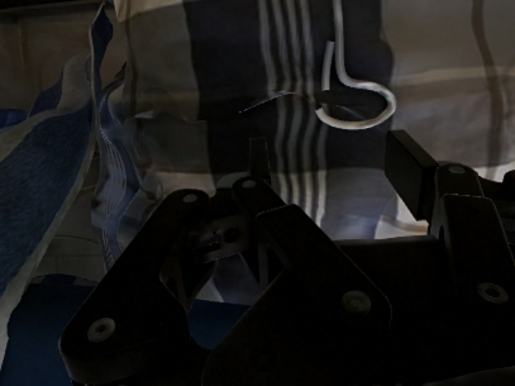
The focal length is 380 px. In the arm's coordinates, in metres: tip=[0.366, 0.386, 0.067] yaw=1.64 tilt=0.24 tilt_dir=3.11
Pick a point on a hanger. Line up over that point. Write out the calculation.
Hanger: pixel (339, 20)
Spot straight below the gripper: (287, 114)
Error right in the picture ≈ 0.040 m
Error up in the picture ≈ 0.071 m
Picture right, in the arm's axes = (cos(yaw), sin(yaw)) = (cos(1.64), sin(1.64)) = (-0.069, 0.998)
Picture up, in the arm's axes = (-sin(yaw), cos(yaw)) = (-0.998, -0.069)
Move = error right * picture right + error up * picture up = 0.040 * (-0.069, 0.998) + 0.071 * (-0.998, -0.069) = (-0.074, 0.035) m
Goal = tip + move = (0.366, 0.386) + (-0.074, 0.035) = (0.292, 0.421) m
Distance to move = sqrt((-0.074)^2 + 0.035^2) = 0.082 m
Already lined up (within 0.02 m)? 0.082 >= 0.02, so no
